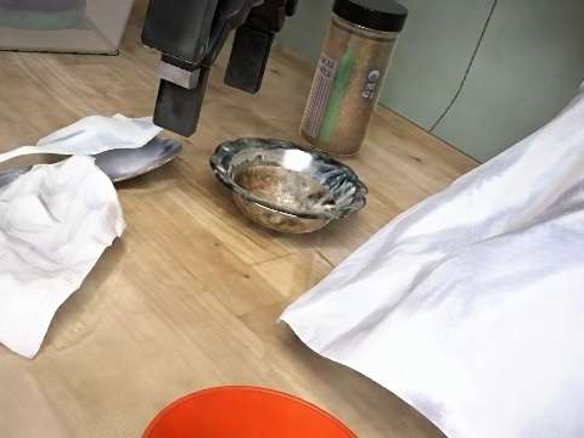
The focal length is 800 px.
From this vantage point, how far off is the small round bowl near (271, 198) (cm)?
Approx. 47.5 centimeters
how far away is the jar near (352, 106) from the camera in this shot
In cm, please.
Approx. 54.1 centimeters
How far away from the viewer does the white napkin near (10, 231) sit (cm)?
Approx. 37.7 centimeters
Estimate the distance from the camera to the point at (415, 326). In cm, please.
Approx. 28.7 centimeters
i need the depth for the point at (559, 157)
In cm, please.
Approx. 36.3 centimeters
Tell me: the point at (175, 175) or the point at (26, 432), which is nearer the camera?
The point at (26, 432)
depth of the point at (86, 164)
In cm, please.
Approx. 40.4 centimeters
